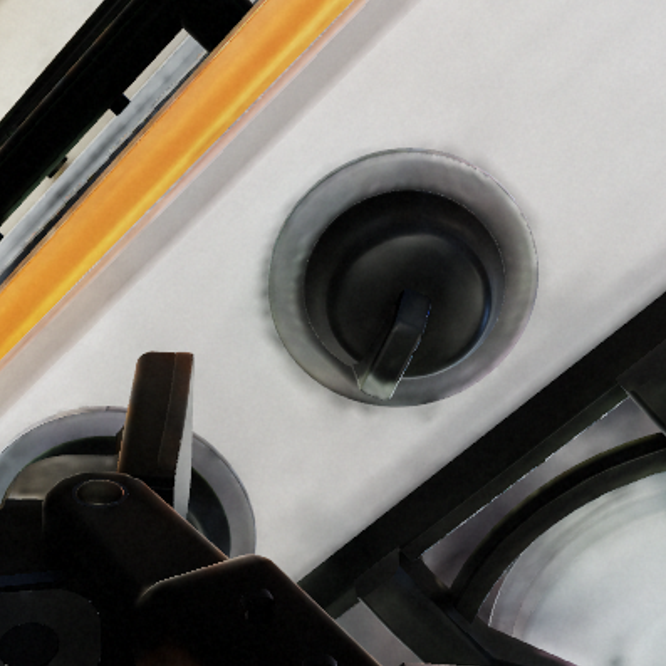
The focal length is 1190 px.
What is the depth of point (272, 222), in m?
0.22
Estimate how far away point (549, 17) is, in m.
0.20
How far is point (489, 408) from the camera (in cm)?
23.4
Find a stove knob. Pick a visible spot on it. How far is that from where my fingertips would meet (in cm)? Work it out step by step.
Where the fingertips would meet: at (445, 398), depth ~ 17.2 cm
Stove knob: at (364, 282), depth ~ 20.9 cm
Forward = object depth - fingertip depth = 20.9 - 17.2 = 3.7 cm
Right of the fingertips ~ -0.6 cm
Down from the fingertips ~ -2.2 cm
Straight-line distance = sqrt(forward**2 + right**2 + down**2) = sqrt(3.7**2 + (-0.6)**2 + (-2.2)**2) = 4.3 cm
